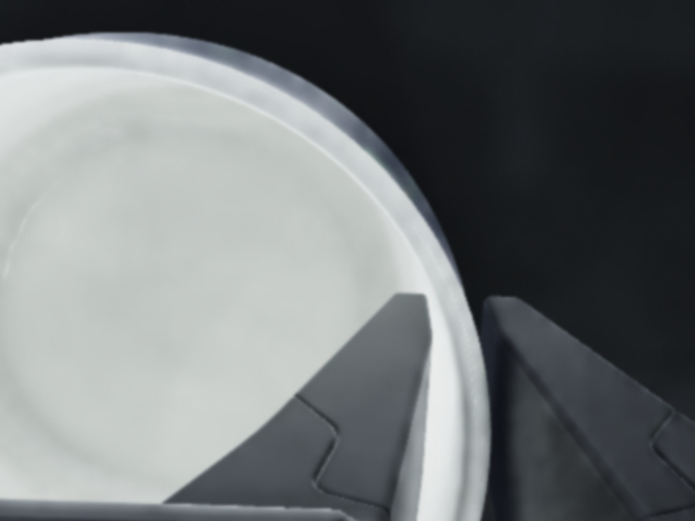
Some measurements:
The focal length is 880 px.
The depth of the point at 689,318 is 0.188 meters.
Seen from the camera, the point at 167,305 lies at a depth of 0.169 meters.
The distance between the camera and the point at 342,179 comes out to 0.164 meters.
